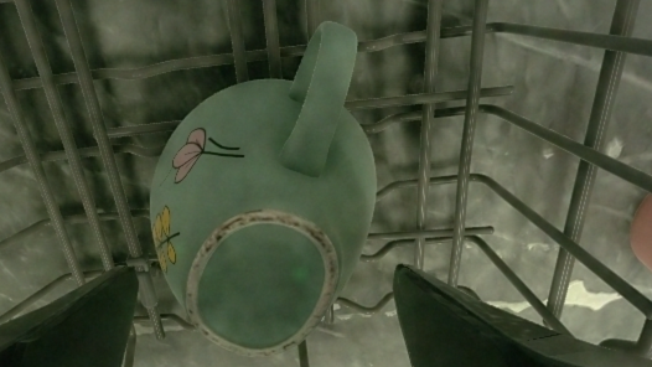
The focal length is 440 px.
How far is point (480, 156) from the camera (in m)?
0.193
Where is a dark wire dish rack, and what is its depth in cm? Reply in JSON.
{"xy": [629, 0], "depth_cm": 10.6}
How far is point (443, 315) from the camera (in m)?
0.110
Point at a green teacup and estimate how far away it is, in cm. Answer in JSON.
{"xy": [274, 164], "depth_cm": 12.2}
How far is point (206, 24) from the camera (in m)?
0.164
